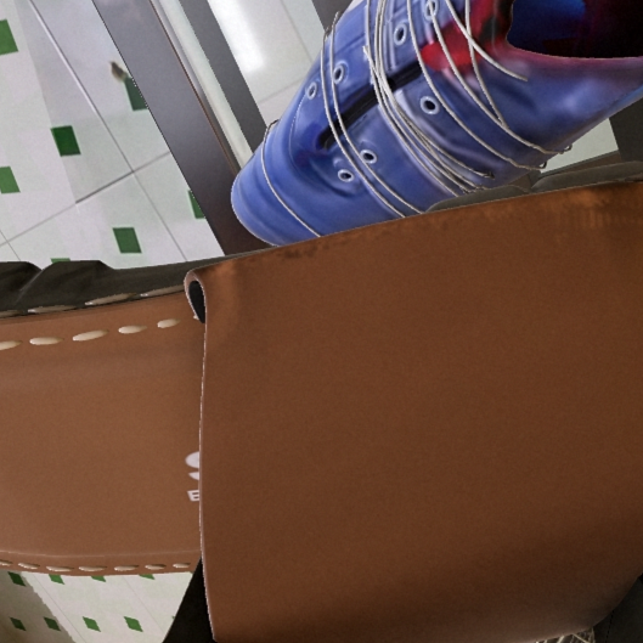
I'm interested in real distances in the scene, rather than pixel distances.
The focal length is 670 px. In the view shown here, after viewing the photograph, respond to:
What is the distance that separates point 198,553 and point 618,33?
0.187 meters

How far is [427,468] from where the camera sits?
8.3cm

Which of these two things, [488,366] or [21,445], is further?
[21,445]

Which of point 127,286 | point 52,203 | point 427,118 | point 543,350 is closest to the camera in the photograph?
point 543,350

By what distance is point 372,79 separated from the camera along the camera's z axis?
19.3 centimetres

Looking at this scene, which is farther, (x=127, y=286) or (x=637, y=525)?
(x=127, y=286)

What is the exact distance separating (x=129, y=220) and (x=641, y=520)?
0.892 meters

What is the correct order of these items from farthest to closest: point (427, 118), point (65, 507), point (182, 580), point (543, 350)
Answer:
point (182, 580) → point (427, 118) → point (65, 507) → point (543, 350)

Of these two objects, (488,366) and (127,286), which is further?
(127,286)

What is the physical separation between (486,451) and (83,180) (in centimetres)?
91.8

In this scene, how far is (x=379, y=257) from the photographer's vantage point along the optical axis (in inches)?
3.40

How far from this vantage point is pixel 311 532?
84mm

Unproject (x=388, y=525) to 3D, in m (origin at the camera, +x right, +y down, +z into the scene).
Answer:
(0.008, 0.025, 0.084)

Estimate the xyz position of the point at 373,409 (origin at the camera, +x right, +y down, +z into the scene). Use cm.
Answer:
(0.6, 1.1, 8.2)

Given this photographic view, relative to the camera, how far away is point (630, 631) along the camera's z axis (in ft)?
0.331

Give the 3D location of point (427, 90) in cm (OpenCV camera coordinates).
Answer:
(2.9, -6.3, 17.9)

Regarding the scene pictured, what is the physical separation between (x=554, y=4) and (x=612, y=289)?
0.152 m

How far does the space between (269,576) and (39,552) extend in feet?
0.302

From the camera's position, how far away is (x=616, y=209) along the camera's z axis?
0.085 m

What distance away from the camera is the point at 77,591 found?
1.521m

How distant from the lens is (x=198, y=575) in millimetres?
97

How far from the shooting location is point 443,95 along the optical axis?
17.8cm

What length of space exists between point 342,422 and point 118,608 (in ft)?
5.207
